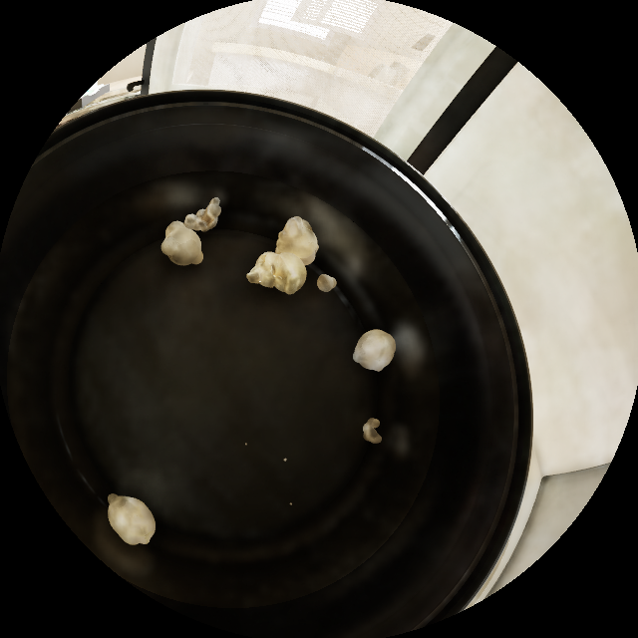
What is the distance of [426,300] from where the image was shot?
0.080 m

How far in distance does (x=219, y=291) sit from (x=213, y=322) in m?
0.012

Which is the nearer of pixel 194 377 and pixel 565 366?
pixel 194 377

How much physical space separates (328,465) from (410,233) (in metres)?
0.089

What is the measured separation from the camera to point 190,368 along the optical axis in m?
0.061

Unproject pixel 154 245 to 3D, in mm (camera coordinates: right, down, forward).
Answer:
(-65, -29, 69)

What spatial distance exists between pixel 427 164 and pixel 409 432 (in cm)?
19.0

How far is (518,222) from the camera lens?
0.322 ft

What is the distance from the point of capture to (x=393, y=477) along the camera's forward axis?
2.47 inches

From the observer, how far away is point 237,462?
5.5 cm

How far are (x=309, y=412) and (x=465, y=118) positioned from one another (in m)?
0.215

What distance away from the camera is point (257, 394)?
6.7 centimetres

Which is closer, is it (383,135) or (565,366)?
(565,366)

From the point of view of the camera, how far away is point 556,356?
0.331 feet

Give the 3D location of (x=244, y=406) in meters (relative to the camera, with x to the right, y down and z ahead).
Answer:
(-0.023, 0.027, 0.063)

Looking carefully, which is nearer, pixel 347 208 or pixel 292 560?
pixel 292 560

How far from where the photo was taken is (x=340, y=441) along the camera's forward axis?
71mm

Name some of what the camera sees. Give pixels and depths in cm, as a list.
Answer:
- small popcorn crumb (196, 221): 7.4 cm
